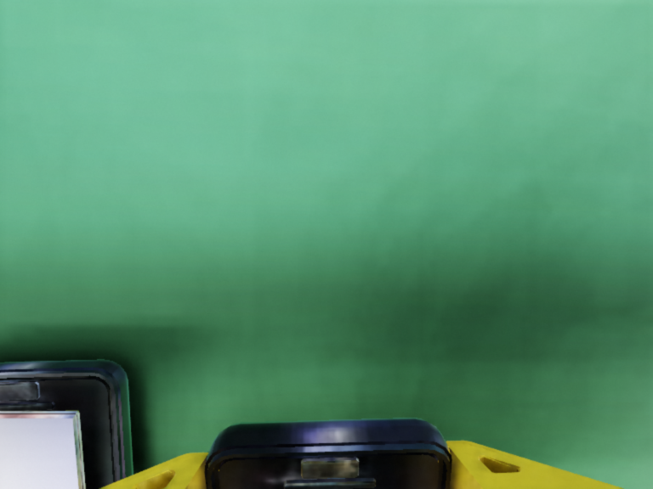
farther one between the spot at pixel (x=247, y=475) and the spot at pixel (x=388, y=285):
the spot at pixel (x=388, y=285)
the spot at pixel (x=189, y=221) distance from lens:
11 cm
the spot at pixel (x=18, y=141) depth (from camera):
10 cm
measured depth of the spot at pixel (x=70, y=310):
11 cm
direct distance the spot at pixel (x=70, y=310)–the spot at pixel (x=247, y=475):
6 cm
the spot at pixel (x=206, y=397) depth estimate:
11 cm
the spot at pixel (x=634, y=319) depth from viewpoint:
12 cm
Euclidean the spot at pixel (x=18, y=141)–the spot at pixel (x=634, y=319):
17 cm
